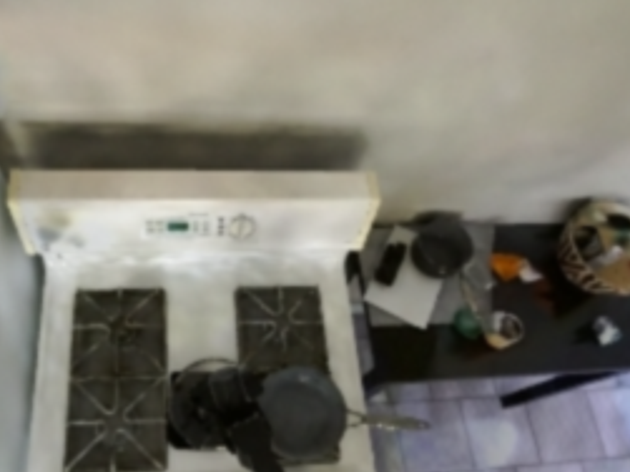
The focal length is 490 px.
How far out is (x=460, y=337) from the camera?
1480mm

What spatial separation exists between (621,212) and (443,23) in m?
1.00

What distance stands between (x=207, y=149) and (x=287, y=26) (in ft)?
1.17

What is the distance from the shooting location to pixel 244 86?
1065 mm

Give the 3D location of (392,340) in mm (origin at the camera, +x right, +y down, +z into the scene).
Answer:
(208, 321, 1423)

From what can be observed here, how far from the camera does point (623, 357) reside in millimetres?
1575

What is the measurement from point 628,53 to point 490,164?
0.35 m

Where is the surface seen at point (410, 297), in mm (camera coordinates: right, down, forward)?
(265, 207, 1503)

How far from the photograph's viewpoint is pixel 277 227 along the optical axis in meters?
1.09

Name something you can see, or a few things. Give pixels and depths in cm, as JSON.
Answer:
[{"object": "white board", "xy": [405, 289], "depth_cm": 151.2}, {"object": "round container", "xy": [613, 219], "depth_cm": 169.9}]

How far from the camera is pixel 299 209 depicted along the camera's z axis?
1068mm

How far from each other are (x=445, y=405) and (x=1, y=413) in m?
1.81

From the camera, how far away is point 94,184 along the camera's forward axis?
95.7 cm

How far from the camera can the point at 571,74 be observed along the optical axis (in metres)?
1.21

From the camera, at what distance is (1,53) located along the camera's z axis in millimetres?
892
